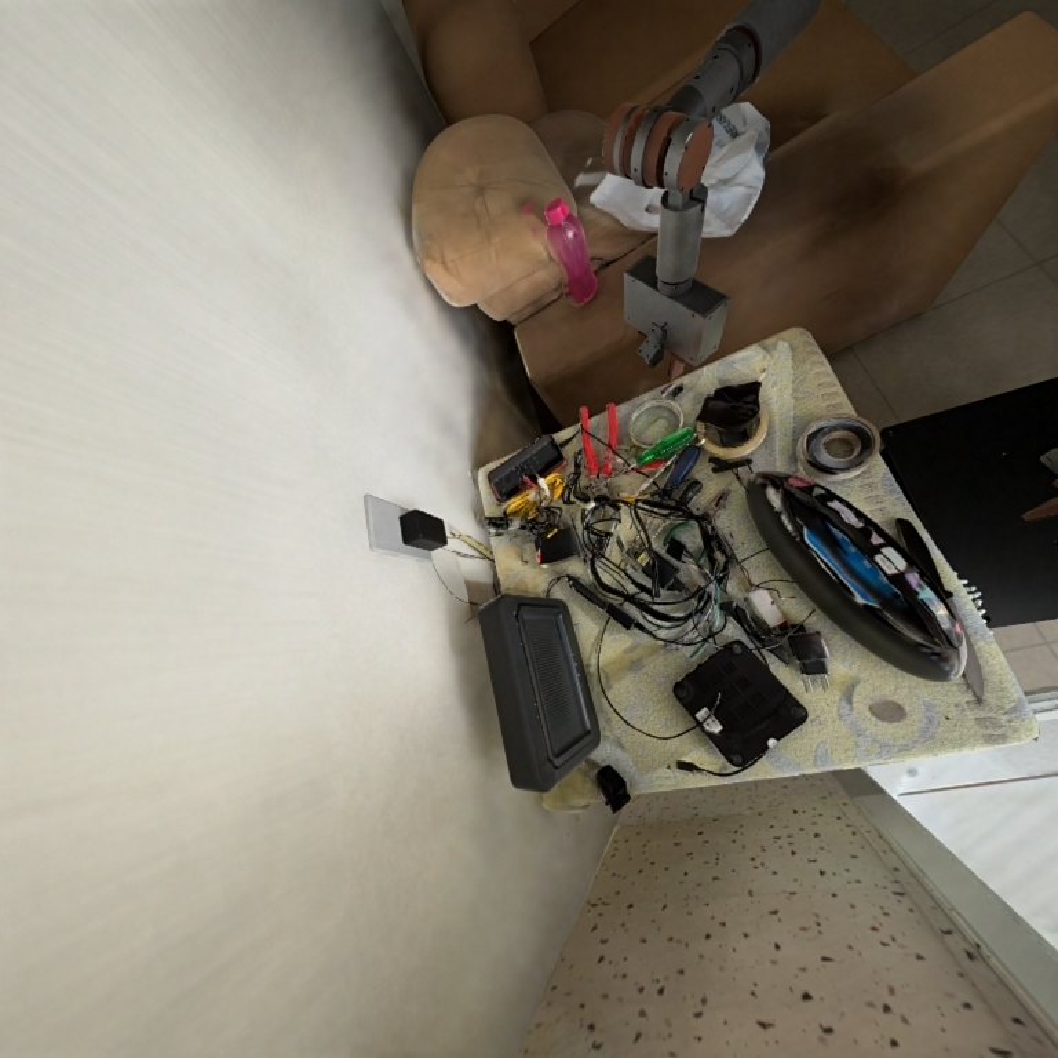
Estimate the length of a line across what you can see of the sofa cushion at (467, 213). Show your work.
Actual size ≈ 42.7 cm
Endpoints: (413, 245), (553, 164)
Size in the image = √((553 − 413)² + (245 − 164)²) = 162 px
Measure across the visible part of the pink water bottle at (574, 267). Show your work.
Actual size ≈ 18.6 cm
Endpoints: (560, 222), (586, 301)
Size in the image = √((586 − 560)² + (301 − 222)²) = 83 px
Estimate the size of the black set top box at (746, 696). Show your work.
Actual size ≈ 12.7 cm
Endpoints: (702, 732), (774, 675)
Size in the image = √((774 − 702)² + (732 − 675)²) = 92 px
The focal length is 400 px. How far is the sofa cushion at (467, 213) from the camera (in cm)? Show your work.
Distance from the camera = focal length × actual size / size in the image = 400 × 42.7 / 162 = 105.4 cm
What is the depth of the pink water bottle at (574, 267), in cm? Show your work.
Distance from the camera = focal length × actual size / size in the image = 400 × 18.6 / 83 = 89.6 cm
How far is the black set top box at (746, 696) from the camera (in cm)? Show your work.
Distance from the camera = focal length × actual size / size in the image = 400 × 12.7 / 92 = 55.2 cm
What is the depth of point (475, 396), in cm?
109.1
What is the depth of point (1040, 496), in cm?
80.4
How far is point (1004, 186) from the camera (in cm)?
87.2
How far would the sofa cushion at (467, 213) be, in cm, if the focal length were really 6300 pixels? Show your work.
Distance from the camera = focal length × actual size / size in the image = 6300 × 42.7 / 162 = 1660.6 cm
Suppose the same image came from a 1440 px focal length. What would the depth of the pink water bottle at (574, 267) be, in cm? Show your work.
Distance from the camera = focal length × actual size / size in the image = 1440 × 18.6 / 83 = 322.7 cm
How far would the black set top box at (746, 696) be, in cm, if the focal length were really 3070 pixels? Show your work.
Distance from the camera = focal length × actual size / size in the image = 3070 × 12.7 / 92 = 423.8 cm
